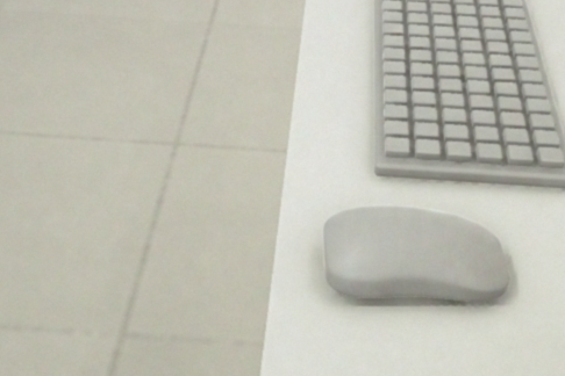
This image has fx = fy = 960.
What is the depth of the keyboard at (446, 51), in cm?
71.7
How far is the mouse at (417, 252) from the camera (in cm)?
52.2
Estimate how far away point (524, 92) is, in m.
0.652
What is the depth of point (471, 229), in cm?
52.2
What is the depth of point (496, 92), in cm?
65.1
